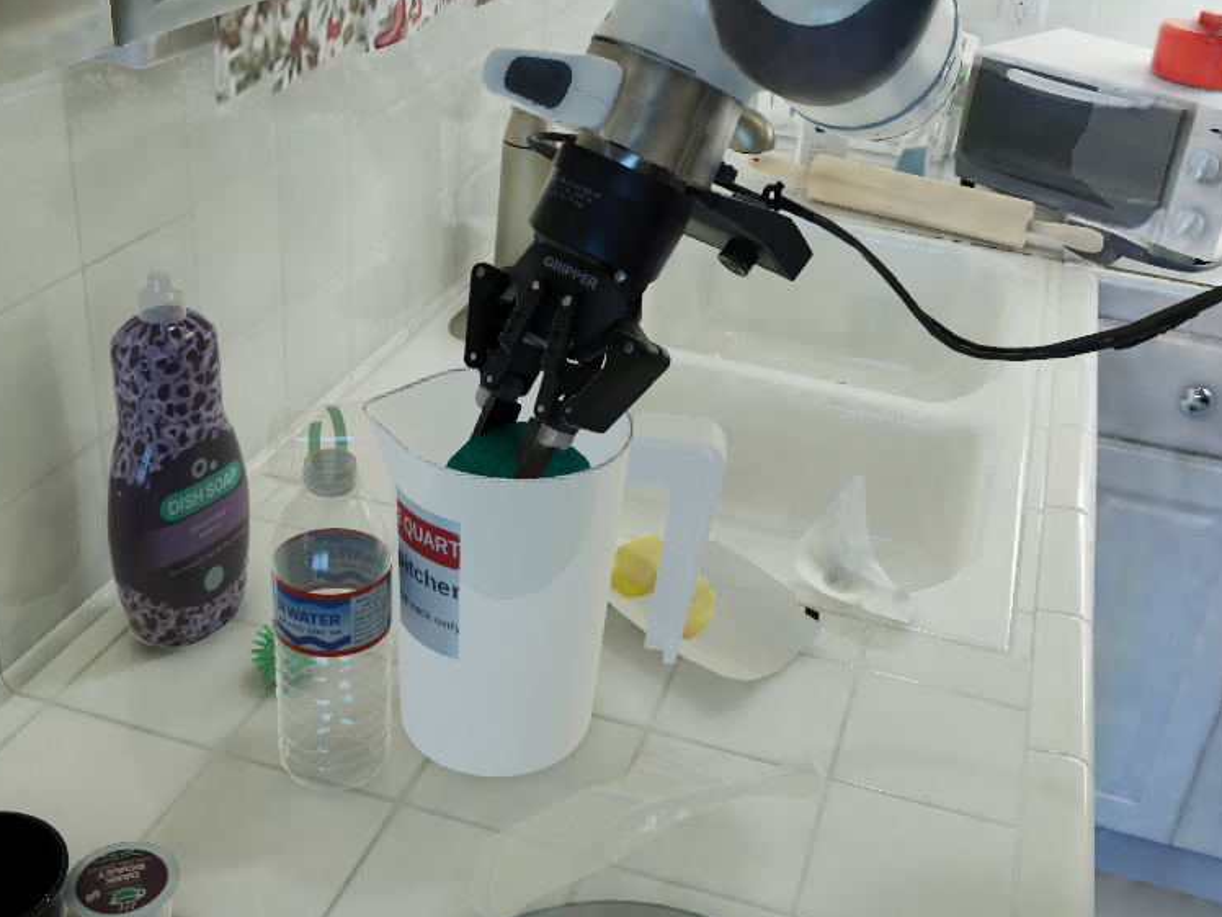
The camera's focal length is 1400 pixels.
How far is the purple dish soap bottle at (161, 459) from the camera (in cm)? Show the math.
Real size ≈ 8.4 cm
Edges: (111, 459), (244, 459)
Size in pixels = 244 − 111 = 133 px
Depth = focal length × real size / size in pixels = 1400 × 8.4 / 133 = 88.4 cm
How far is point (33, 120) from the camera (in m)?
0.742
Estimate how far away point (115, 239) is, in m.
0.834
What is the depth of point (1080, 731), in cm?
88.3
